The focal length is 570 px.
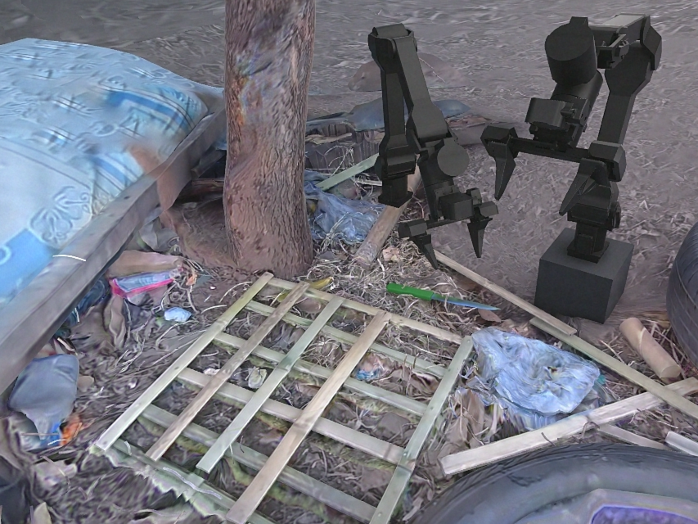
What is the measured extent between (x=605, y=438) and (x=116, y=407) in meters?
0.853

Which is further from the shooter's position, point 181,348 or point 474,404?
point 181,348

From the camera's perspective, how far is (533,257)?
135.2 centimetres

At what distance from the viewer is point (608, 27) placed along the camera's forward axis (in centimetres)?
77.7

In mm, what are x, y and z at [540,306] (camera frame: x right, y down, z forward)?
(402, 94, 1205)

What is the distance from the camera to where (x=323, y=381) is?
3.473 ft

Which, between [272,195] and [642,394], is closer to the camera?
[642,394]

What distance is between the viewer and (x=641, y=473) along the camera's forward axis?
624 mm

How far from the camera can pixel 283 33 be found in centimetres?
107.0

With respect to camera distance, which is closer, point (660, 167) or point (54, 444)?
point (54, 444)

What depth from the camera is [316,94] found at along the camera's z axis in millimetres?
2083

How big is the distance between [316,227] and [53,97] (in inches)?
28.22

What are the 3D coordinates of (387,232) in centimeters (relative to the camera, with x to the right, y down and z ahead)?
(9.4, -7.3, 140.7)

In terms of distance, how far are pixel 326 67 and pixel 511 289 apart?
4.823ft

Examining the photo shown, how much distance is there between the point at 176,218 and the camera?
1438 mm

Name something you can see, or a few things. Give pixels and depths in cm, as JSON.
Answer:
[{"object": "blue-grey plastic bag", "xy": [35, 395], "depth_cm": 105.0}, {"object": "flat beige strip", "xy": [524, 303], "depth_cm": 117.3}, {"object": "long flat strip", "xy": [611, 364], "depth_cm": 102.9}]

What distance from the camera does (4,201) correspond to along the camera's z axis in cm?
113.4

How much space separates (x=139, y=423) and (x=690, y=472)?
842 millimetres
